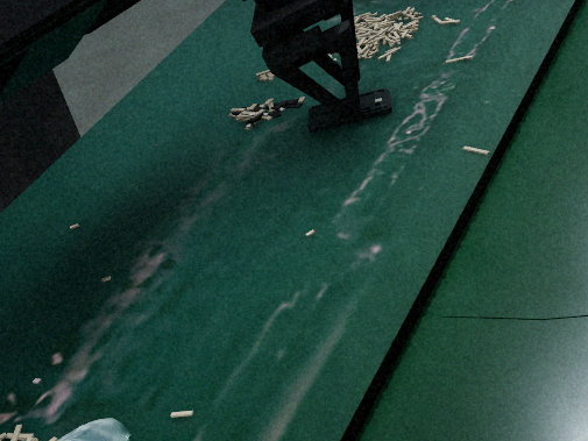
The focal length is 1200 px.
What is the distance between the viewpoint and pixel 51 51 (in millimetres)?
773

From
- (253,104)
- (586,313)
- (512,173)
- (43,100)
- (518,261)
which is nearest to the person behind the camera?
(586,313)

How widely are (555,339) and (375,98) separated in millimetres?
348

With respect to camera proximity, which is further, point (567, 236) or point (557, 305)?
point (567, 236)

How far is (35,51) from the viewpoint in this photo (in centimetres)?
74.1

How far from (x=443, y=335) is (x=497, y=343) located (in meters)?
0.036

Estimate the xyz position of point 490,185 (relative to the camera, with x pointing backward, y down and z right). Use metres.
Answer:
(-0.830, -0.024, 0.136)

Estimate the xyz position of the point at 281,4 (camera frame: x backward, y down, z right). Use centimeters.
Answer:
(-89.3, -16.1, -0.9)

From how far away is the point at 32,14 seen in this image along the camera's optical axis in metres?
0.713

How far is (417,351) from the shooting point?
2.268 ft

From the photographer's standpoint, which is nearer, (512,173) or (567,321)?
(567,321)

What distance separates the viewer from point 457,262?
0.760 m

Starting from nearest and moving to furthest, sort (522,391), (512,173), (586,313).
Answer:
(522,391)
(586,313)
(512,173)

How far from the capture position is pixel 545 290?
70.7cm

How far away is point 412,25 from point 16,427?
546 millimetres

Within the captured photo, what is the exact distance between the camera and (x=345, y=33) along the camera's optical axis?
0.875m

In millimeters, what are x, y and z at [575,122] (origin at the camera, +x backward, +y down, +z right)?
(-873, -71, 205)

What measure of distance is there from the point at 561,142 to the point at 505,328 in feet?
0.709

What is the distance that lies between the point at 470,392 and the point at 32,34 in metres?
0.329

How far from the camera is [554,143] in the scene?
855 mm

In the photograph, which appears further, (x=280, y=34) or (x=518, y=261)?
(x=280, y=34)

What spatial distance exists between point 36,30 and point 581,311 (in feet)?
1.174

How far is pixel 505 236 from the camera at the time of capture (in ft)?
2.523
